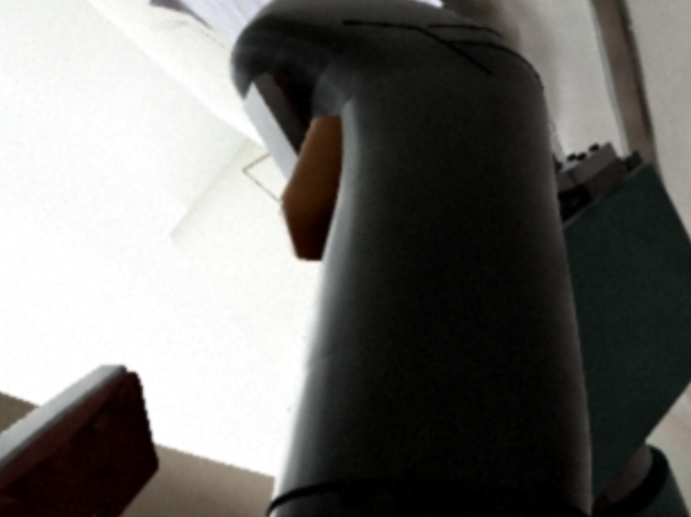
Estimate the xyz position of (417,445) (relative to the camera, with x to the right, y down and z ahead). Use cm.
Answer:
(0.8, 2.1, 6.0)

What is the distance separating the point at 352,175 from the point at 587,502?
7.3 centimetres

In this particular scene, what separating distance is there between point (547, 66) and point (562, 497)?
0.30 meters

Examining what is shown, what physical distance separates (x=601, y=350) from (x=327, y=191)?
9.9 cm

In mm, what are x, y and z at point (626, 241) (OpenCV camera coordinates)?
(90, -8, 164)

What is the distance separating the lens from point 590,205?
0.17m

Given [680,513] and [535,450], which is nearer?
[535,450]

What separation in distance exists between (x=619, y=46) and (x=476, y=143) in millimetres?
205

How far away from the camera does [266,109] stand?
14.8 cm

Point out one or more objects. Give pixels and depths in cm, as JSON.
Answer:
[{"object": "black electric scissors", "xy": [427, 325], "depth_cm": 7.2}]

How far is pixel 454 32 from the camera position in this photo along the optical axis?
135mm

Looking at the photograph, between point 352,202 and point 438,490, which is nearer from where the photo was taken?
point 438,490

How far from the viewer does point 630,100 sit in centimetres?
27.6

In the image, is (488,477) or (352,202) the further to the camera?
(352,202)

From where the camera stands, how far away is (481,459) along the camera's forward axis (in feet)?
0.19

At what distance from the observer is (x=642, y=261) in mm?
166

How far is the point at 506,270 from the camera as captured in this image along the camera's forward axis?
0.08 metres

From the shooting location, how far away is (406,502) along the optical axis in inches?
2.21
